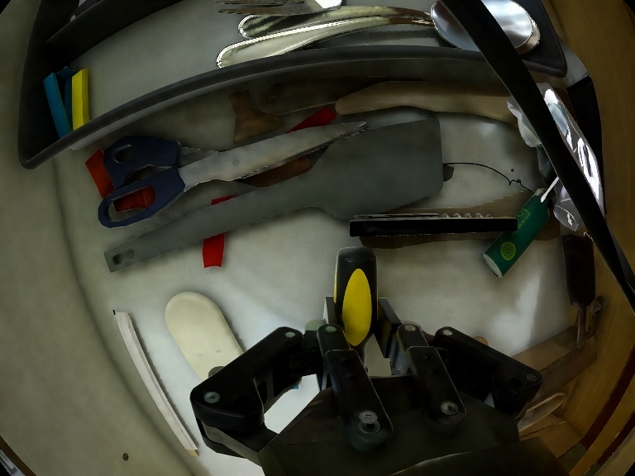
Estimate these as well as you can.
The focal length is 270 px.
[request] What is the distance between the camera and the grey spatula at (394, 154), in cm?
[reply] Roughly 16 centimeters from the viewpoint.
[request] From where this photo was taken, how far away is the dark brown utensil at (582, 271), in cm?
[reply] About 17 centimeters from the camera.
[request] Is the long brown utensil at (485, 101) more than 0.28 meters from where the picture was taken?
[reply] No.
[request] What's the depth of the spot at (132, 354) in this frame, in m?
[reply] About 0.19 meters from the camera.
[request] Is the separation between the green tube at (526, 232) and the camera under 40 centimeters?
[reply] Yes.
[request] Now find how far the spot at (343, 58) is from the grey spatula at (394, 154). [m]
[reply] Somewhere around 0.07 meters.
